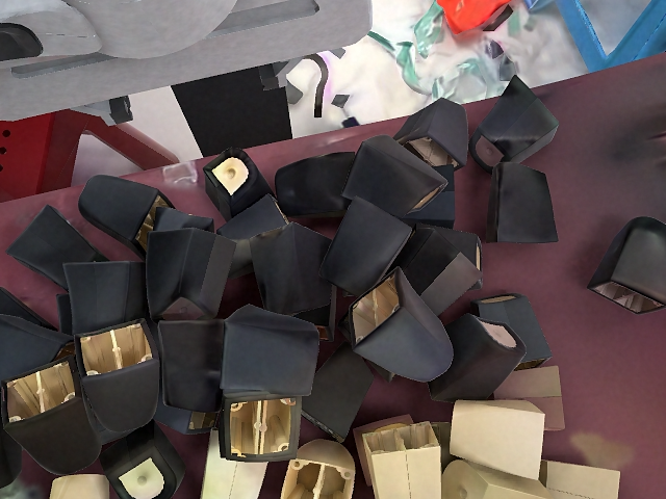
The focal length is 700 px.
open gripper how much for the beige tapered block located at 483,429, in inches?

2.8 inches

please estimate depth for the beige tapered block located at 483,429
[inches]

21.9 inches

